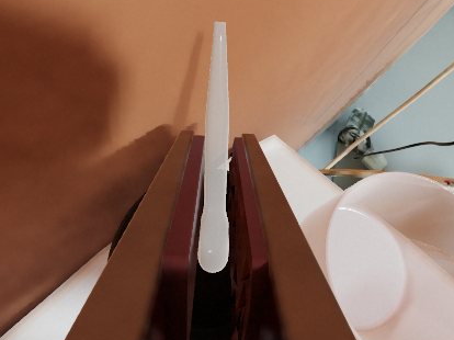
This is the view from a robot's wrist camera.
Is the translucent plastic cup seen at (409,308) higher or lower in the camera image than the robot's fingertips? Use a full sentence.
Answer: The translucent plastic cup seen at (409,308) is lower in the camera image.
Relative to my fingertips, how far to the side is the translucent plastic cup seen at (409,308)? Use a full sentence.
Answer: The horizontal offset in the image from the tool tip to the translucent plastic cup seen at (409,308) is 9.2 centimetres right.
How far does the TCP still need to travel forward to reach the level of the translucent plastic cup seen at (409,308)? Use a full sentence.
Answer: Only counting the approach direction, the translucent plastic cup seen at (409,308) is forward of the fingertip plane by 2.2 centimetres.
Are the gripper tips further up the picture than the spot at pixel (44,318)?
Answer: Yes.
